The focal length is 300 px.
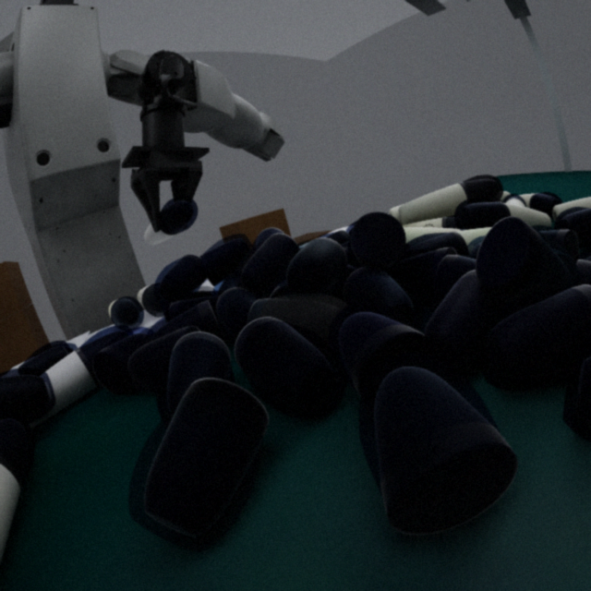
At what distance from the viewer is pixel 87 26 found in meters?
0.34

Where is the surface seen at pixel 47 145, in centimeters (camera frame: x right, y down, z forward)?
(-41.3, -25.0, 34.0)

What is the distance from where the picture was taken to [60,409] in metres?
0.18

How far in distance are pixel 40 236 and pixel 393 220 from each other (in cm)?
55.2

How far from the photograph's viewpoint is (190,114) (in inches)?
14.75

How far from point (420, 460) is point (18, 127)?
648 millimetres

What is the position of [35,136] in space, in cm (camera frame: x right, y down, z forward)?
(-43.0, -26.3, 31.8)

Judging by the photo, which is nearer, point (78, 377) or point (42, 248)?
point (78, 377)

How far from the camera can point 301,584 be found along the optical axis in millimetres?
58

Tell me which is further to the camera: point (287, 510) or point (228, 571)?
point (287, 510)

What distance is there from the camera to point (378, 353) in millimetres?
108

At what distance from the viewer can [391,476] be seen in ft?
0.20

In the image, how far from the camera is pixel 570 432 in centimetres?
6.9

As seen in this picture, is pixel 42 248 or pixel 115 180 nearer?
pixel 42 248

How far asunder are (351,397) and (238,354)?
0.204 feet

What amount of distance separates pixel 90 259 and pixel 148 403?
0.43 meters

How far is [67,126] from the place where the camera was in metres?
0.36

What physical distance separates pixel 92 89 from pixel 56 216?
0.26 meters

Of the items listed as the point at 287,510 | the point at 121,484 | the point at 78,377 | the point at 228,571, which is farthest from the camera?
the point at 78,377

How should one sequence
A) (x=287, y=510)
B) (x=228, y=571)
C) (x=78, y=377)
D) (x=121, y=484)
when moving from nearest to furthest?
(x=228, y=571), (x=287, y=510), (x=121, y=484), (x=78, y=377)

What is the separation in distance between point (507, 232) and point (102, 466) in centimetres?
23.3

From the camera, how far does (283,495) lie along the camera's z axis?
0.09 m

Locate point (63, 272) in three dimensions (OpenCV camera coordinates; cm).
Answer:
(-41.4, -4.0, 42.8)
